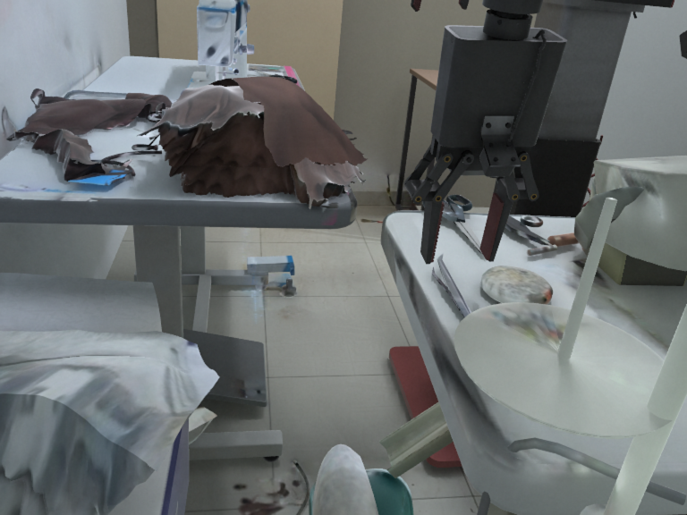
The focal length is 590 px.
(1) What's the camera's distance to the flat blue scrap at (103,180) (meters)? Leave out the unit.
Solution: 0.83
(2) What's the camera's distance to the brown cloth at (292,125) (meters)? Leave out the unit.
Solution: 0.87
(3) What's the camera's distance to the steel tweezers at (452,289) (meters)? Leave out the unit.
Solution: 0.63
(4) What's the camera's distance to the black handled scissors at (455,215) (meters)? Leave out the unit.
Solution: 0.82
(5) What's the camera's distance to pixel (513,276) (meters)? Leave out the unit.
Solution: 0.65
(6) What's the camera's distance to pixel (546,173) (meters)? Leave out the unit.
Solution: 1.28
